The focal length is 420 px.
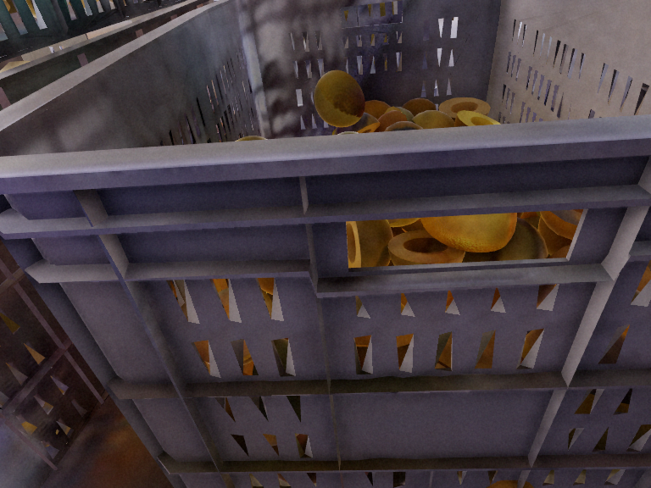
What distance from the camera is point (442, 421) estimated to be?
0.211m

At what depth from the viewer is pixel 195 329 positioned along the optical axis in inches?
6.88

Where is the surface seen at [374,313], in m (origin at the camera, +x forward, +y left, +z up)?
(0.165, -0.019, -0.027)

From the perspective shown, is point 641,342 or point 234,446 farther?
point 234,446

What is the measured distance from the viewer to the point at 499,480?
0.811ft

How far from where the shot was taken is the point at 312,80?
0.589 meters

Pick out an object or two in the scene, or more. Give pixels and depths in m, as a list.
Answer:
- blemished fruit [342,88]: 0.342 m

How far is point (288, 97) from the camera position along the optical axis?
0.604 m

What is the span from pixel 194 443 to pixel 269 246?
0.485 feet

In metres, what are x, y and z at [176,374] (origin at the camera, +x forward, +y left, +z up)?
(0.187, 0.066, -0.058)

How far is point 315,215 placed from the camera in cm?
12.8

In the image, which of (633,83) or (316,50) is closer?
(633,83)

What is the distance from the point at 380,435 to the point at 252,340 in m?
0.093

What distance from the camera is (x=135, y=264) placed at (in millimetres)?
153

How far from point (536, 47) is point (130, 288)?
460mm

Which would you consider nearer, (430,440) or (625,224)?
(625,224)

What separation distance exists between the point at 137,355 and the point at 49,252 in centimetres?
6.1

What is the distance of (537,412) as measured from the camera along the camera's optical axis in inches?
8.04
